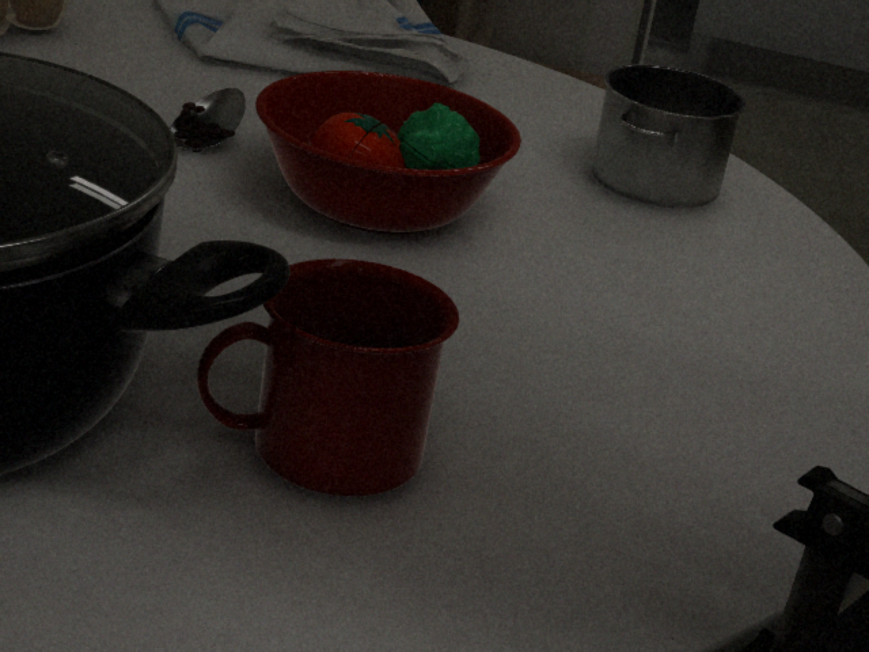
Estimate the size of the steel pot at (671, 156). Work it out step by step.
Physical size ~ 8.7 cm
Endpoints: (600, 120), (729, 152)
Size in the image = sqrt((729 - 600)**2 + (152 - 120)**2) = 133 px
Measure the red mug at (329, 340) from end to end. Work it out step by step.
Physical size ~ 11.1 cm
Endpoints: (291, 483), (351, 259)
Size in the image = sqrt((351 - 291)**2 + (483 - 259)**2) = 232 px
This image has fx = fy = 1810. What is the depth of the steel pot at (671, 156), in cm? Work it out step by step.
Distance = focal length * physical size / size in the image = 1810 * 8.7 / 133 = 118.4 cm
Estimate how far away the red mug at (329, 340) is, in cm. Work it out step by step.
Distance = focal length * physical size / size in the image = 1810 * 11.1 / 232 = 86.6 cm
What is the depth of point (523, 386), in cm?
94.4
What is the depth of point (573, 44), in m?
2.103
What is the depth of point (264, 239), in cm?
105.4
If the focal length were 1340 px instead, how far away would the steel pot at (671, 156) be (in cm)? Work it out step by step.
Distance = focal length * physical size / size in the image = 1340 * 8.7 / 133 = 87.7 cm
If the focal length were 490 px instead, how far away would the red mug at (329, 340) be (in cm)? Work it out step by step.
Distance = focal length * physical size / size in the image = 490 * 11.1 / 232 = 23.4 cm
